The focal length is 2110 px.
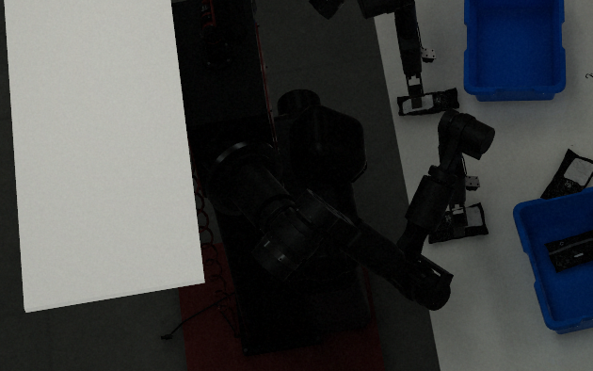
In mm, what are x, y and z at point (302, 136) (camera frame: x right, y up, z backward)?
(13, 106, -4525)

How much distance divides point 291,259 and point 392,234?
128.4 centimetres

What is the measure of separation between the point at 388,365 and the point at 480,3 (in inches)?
35.43

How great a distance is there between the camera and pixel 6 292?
17.418 feet

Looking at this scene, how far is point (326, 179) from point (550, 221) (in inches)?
19.47

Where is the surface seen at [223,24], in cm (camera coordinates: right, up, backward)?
(-14.1, 31.2, -408.3)

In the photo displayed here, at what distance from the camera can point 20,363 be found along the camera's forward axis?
5194 millimetres

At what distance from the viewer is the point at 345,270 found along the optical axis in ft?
15.452

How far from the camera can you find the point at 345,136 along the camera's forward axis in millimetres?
4538

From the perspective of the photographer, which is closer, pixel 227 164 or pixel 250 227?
pixel 227 164

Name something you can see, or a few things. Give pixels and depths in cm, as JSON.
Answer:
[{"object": "blue bin", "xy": [502, 54], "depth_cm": 484.7}]

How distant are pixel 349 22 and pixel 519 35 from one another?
2.848ft

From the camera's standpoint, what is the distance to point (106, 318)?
523.7 centimetres

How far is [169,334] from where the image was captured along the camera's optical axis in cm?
515.8

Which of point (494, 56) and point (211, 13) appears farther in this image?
point (494, 56)

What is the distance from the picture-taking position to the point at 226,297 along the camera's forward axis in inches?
204.19

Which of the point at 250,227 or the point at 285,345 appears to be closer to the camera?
the point at 250,227

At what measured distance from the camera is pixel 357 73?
5.556 m
